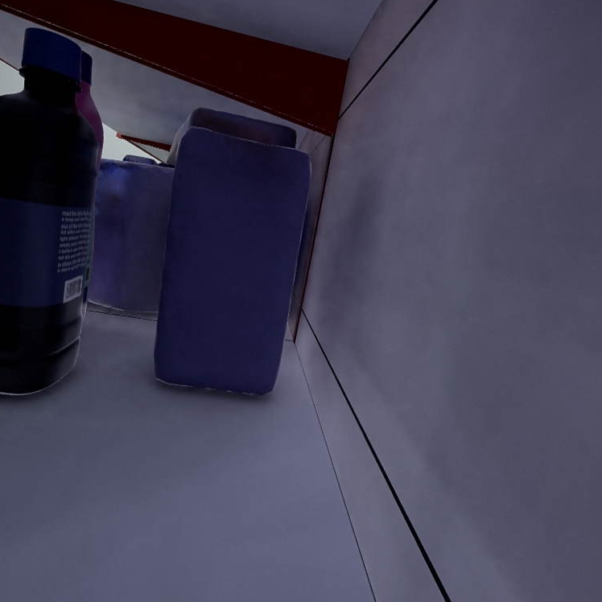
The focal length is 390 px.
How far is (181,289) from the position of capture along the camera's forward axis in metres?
0.262

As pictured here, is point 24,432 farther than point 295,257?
No

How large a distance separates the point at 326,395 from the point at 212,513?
0.370 feet

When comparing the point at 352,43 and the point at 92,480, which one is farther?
the point at 352,43

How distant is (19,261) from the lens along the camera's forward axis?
0.686 feet

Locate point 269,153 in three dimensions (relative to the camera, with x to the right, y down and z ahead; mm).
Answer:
(-21, -96, 255)

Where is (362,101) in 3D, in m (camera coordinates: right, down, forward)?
(0.047, -0.152, 0.301)

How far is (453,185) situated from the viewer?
0.136 metres

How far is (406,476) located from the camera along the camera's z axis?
0.136m

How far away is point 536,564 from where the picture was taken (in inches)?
3.06

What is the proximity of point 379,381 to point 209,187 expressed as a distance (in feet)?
0.535

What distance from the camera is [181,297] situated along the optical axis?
263 mm

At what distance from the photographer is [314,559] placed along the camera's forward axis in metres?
0.156

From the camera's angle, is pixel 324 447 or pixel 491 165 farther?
pixel 324 447

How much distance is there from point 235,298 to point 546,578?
219mm

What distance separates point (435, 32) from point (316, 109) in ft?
0.765

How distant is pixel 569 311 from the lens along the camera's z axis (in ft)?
0.261
